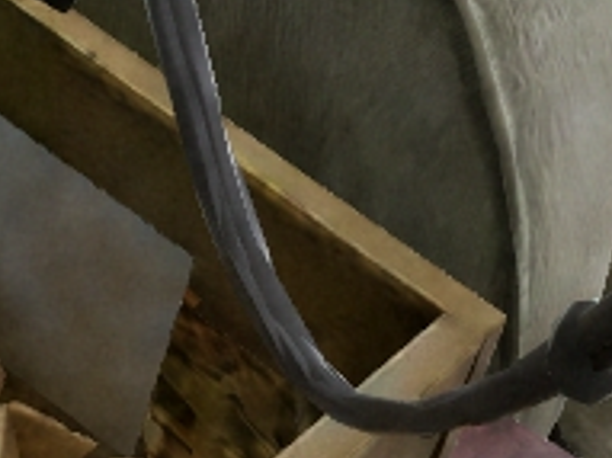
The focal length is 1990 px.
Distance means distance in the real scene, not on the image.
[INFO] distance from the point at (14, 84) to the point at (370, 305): 11.1 centimetres
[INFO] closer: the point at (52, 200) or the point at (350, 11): the point at (52, 200)
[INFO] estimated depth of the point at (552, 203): 69.8 centimetres
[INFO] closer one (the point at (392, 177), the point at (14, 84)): the point at (14, 84)
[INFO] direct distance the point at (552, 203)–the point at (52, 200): 24.7 centimetres
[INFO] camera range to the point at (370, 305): 45.2 centimetres
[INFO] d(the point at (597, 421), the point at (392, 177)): 17.7 centimetres
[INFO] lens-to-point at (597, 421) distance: 79.6 centimetres
